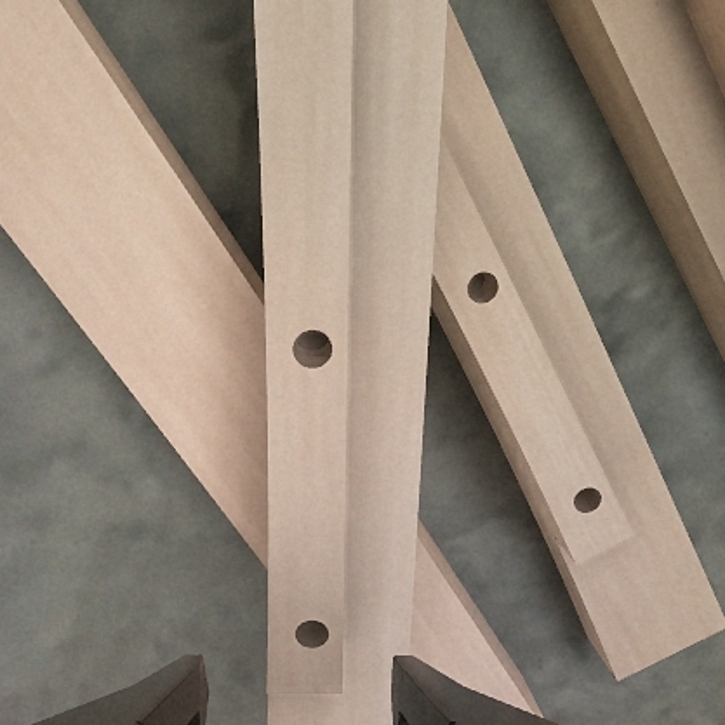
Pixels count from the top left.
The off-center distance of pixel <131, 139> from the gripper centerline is 0.05 m left.
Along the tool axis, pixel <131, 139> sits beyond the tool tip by 0.06 m.
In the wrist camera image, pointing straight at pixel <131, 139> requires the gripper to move up.
